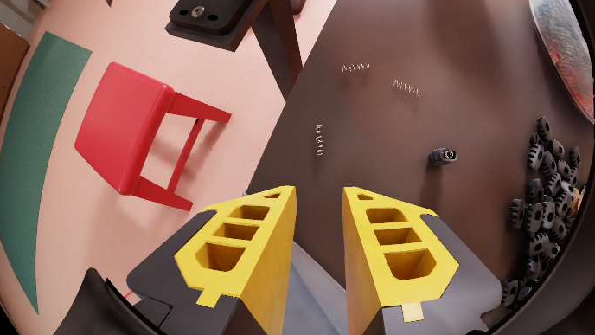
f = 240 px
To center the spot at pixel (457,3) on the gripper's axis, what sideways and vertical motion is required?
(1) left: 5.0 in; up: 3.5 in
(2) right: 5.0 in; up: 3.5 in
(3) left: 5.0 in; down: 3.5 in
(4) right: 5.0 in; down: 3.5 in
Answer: 2
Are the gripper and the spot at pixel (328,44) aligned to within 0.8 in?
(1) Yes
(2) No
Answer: 2
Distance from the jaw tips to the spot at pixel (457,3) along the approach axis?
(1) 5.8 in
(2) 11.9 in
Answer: 1
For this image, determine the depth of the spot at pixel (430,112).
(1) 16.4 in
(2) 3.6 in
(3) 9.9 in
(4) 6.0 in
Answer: 4
